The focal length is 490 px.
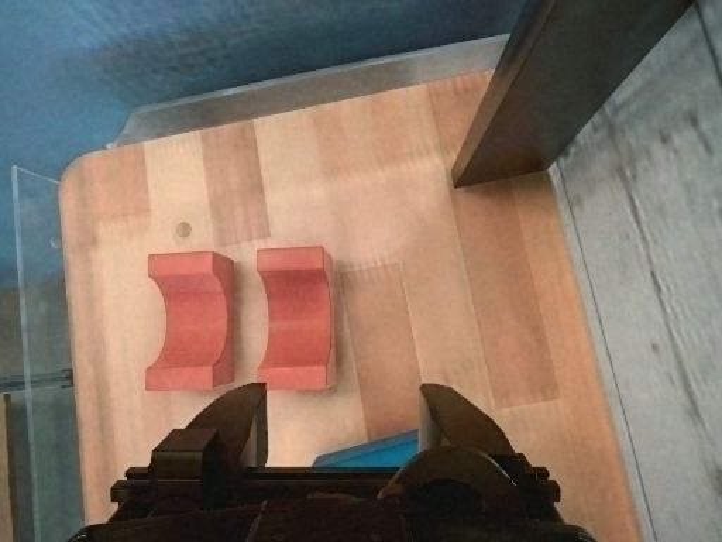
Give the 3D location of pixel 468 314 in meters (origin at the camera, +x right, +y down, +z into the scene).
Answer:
(0.051, 0.020, 0.229)

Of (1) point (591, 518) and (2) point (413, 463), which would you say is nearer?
(2) point (413, 463)

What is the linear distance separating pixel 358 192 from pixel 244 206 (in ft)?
0.190

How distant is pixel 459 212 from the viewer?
236 millimetres

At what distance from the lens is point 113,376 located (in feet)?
0.783

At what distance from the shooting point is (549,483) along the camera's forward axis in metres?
0.109

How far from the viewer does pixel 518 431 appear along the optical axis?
220mm

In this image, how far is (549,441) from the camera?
21.8 centimetres

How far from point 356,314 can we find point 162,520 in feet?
0.487

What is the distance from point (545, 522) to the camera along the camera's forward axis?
0.302ft

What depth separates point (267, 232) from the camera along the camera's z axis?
9.55 inches

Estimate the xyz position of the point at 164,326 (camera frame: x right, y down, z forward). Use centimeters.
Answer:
(-9.7, 2.7, 24.0)

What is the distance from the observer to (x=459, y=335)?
0.228 m

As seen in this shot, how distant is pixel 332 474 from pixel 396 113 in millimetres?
185

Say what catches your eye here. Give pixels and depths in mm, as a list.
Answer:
- red arch block (303, 322): 223 mm

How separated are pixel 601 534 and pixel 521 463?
0.147m
